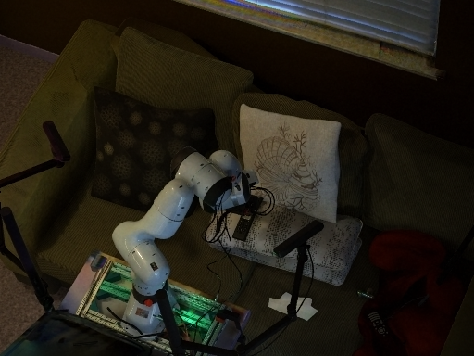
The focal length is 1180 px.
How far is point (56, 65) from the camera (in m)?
4.831
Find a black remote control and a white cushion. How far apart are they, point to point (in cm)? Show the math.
Black remote control: pixel (243, 230), depth: about 451.5 cm
White cushion: pixel (278, 155), depth: about 444.5 cm
Difference across the image: about 31.2 cm
Depth difference = 451.5 - 444.5 = 7.0 cm
Distance = sqrt(difference across the image^2 + depth difference^2) = sqrt(31.2^2 + 7.0^2) = 32.0 cm
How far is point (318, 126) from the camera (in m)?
4.364
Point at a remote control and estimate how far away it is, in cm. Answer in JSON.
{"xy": [387, 333], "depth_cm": 432.5}
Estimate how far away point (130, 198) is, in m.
4.767
